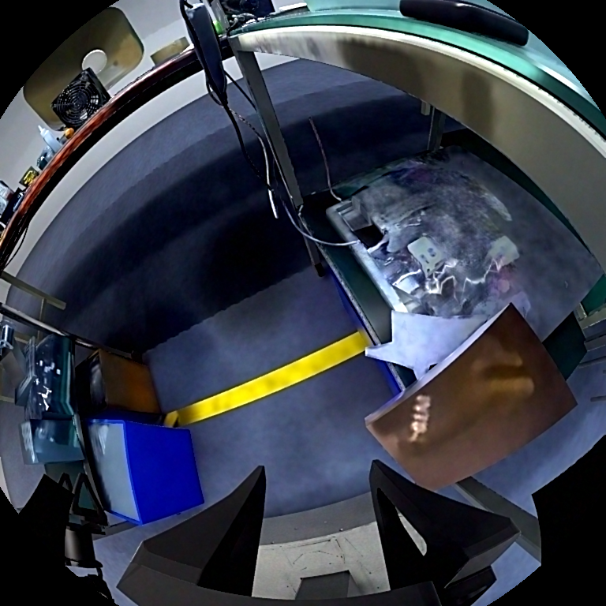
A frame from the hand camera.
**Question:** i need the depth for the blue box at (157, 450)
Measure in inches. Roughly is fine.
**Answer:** 22 inches.

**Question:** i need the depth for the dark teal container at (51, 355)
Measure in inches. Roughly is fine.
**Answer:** 18 inches.

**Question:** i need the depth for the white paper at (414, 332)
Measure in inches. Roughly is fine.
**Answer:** 14 inches.

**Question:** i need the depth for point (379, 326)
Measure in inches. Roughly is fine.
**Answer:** 16 inches.

